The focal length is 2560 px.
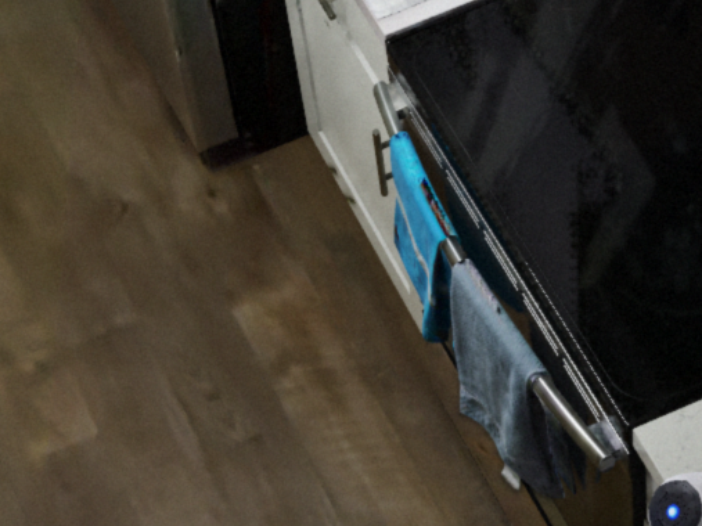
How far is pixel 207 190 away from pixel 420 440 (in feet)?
2.26

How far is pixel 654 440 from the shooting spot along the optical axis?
3.20 meters

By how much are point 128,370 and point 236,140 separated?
0.49 m

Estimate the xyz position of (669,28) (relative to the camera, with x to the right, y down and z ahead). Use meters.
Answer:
(0.449, -0.331, 3.610)

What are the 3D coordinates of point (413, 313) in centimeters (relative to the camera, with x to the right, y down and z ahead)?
(10.5, 8.5, 432.0)

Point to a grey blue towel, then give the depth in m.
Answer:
(503,375), 3.452 m

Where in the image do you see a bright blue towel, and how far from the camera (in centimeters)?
(414, 230), 365.0 centimeters

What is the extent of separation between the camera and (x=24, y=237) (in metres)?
4.67

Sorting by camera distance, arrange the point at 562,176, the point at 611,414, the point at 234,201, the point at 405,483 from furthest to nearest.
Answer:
the point at 234,201 → the point at 405,483 → the point at 562,176 → the point at 611,414

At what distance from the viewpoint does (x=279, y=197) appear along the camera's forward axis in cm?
466.9

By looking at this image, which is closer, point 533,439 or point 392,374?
point 533,439

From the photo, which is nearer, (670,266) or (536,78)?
(670,266)

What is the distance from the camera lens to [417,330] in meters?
4.46

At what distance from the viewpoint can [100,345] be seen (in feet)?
14.79

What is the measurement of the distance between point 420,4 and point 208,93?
93.5 centimetres

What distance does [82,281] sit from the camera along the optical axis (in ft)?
15.08

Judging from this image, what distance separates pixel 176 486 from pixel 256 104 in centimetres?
74.2

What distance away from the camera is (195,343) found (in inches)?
176.76

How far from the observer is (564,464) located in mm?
3583
